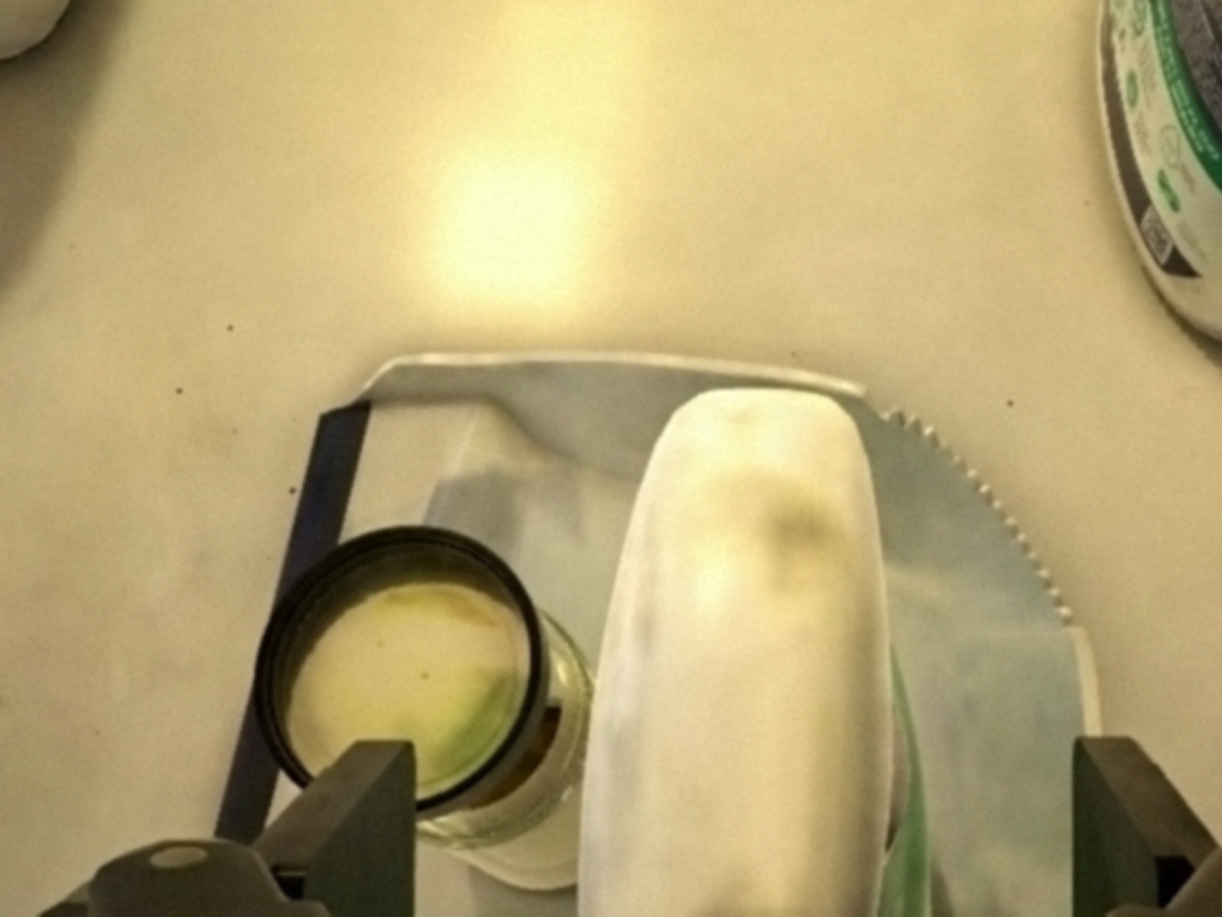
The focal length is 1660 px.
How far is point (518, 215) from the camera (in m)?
0.459
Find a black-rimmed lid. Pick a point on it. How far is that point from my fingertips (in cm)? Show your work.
Where the fingertips would meet: at (747, 823), depth ≈ 16.8 cm
Black-rimmed lid: at (430, 661), depth ≈ 29.8 cm
Forward = object depth − fingertip depth = 29.8 − 16.8 = 13.0 cm
Right of the fingertips ≈ -6.0 cm
Down from the fingertips ≈ 1.6 cm
Distance = √(forward² + right² + down²) = √(13.0² + (-6.0)² + 1.6²) = 14.4 cm
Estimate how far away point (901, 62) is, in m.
0.479
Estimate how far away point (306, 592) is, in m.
0.297
